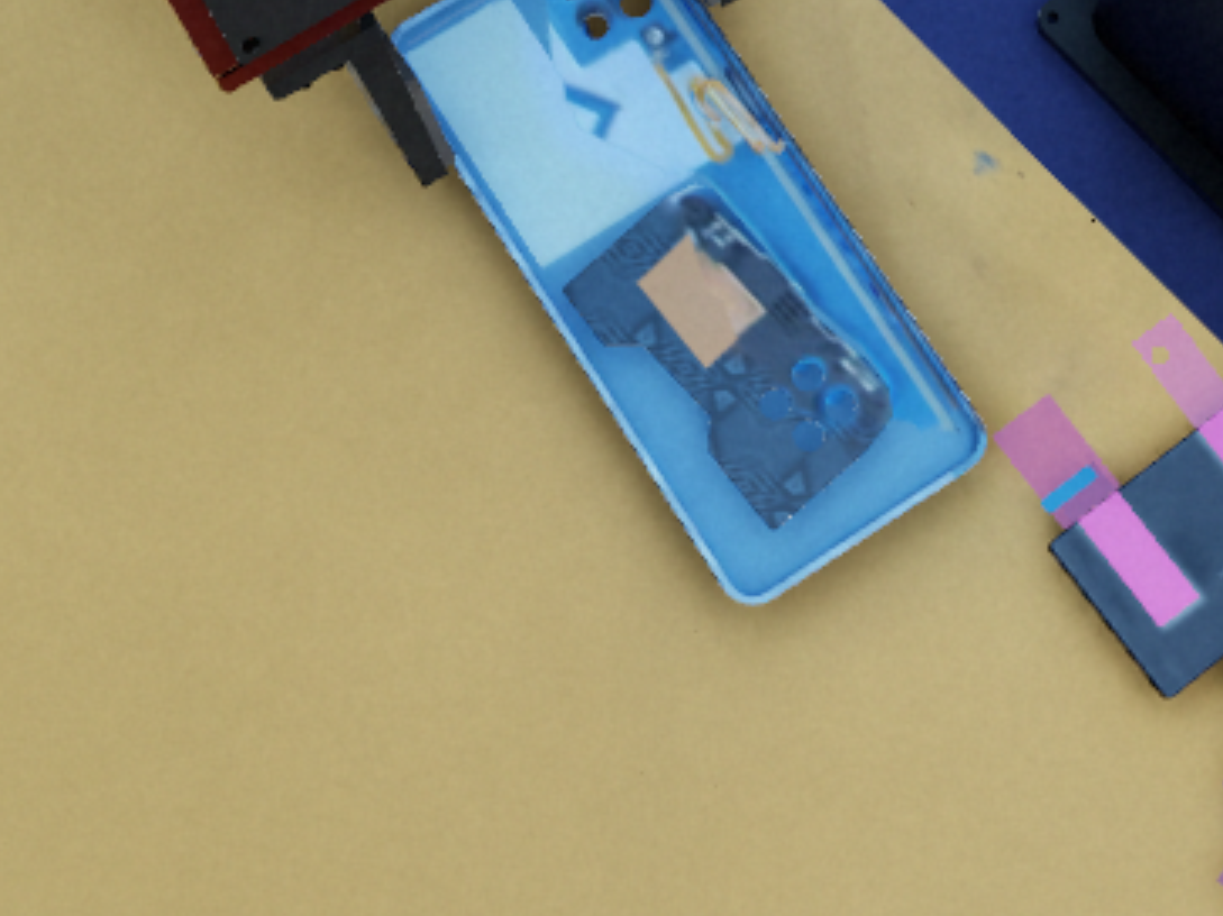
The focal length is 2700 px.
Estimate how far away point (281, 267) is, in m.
0.653
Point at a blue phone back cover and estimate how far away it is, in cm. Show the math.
Pixel: (645, 116)
Opposite edges: (559, 330), (811, 164)
Size in the image = √((811 - 559)² + (330 - 164)²) = 302 px
Real size ≈ 7.2 cm
Depth = focal length × real size / size in the image = 2700 × 7.2 / 302 = 64.4 cm
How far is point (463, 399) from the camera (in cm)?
64.7
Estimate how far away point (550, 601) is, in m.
0.636
